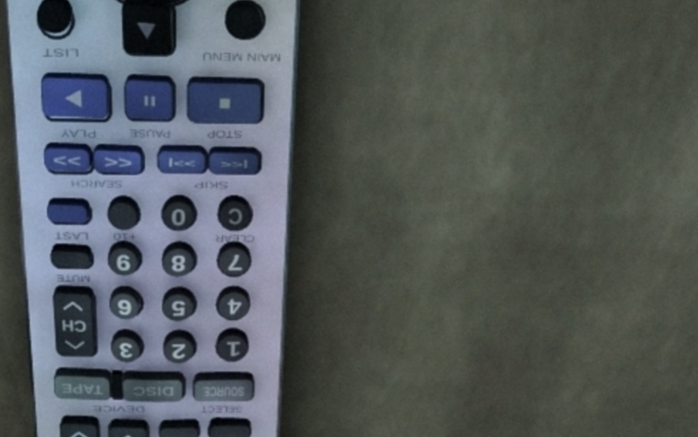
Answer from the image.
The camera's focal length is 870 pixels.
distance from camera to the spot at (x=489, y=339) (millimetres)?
192 millimetres or so.
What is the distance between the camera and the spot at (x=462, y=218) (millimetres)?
181 millimetres or so.
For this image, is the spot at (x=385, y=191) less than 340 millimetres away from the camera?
yes
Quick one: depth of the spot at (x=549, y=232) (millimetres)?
Approximately 186 millimetres.
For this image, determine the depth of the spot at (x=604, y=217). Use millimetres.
Maybe 187 millimetres.
